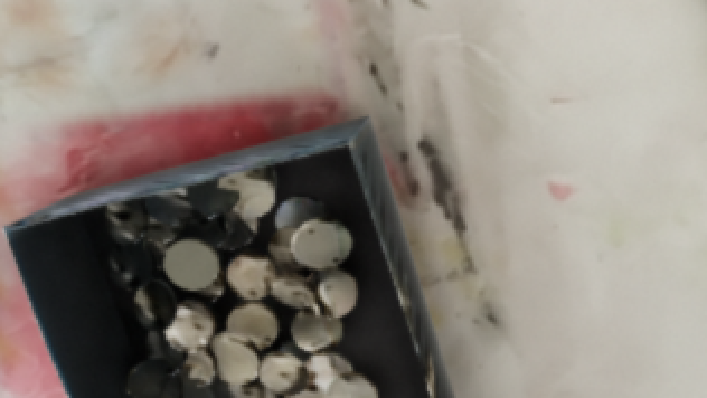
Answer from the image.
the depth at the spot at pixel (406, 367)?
Its depth is about 218mm.
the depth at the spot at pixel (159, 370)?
Its depth is about 220mm.
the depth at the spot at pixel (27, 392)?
Its depth is about 238mm.
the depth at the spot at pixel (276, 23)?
Its depth is about 201mm.
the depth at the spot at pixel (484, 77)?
Its depth is about 196mm.
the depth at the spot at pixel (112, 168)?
Its depth is about 217mm.
